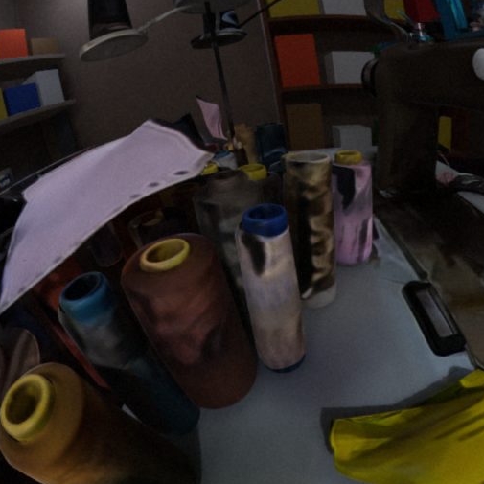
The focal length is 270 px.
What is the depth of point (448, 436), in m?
0.072
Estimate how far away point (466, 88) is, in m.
0.149
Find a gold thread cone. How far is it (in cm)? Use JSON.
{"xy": [101, 447], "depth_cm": 5.9}
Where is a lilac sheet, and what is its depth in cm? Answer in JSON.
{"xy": [88, 187], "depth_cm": 14.7}
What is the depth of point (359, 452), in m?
0.095
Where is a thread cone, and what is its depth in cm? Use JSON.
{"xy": [277, 274], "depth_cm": 12.5}
